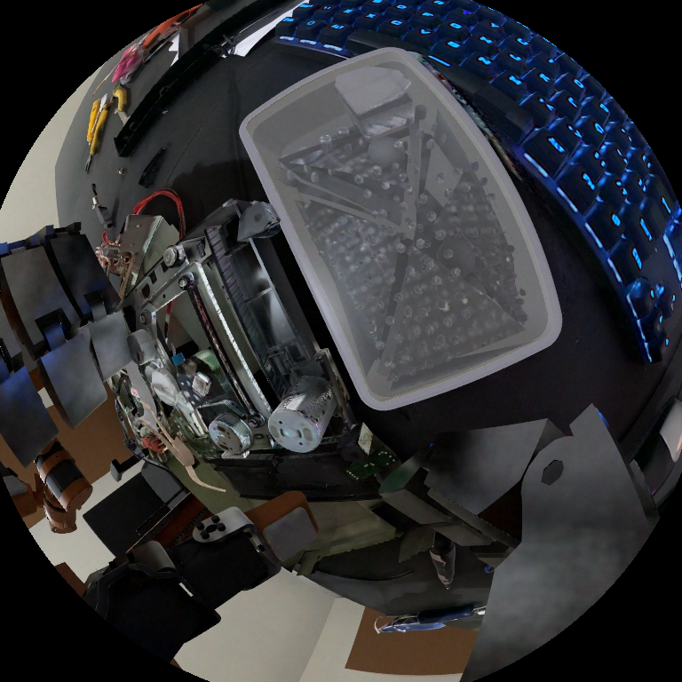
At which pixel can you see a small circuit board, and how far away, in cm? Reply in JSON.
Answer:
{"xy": [374, 466], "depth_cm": 12.6}

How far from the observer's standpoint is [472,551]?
92 millimetres

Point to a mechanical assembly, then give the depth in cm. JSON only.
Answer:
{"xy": [276, 438], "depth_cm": 10.2}

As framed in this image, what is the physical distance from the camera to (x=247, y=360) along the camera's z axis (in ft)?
0.506

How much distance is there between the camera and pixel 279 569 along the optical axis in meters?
0.083

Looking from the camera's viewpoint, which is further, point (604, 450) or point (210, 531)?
point (210, 531)

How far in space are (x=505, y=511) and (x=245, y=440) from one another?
0.125 meters

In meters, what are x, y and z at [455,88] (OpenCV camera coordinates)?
(0.055, -0.123, 0.068)

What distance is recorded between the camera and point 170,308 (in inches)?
6.54

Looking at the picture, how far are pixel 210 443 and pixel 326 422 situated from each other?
7.9 centimetres

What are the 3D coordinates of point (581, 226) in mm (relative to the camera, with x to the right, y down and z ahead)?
(121, -58, 76)

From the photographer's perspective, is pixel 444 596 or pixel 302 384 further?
pixel 444 596

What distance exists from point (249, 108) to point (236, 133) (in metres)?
0.023

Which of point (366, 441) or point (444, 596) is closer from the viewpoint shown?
point (366, 441)

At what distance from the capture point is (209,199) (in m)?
0.145

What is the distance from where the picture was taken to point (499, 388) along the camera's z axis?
0.123m

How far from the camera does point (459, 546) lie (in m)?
0.160

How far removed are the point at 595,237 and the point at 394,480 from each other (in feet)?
0.529

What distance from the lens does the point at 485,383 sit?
125 mm

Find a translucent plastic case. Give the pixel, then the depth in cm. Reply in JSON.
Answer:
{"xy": [392, 238], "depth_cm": 8.3}
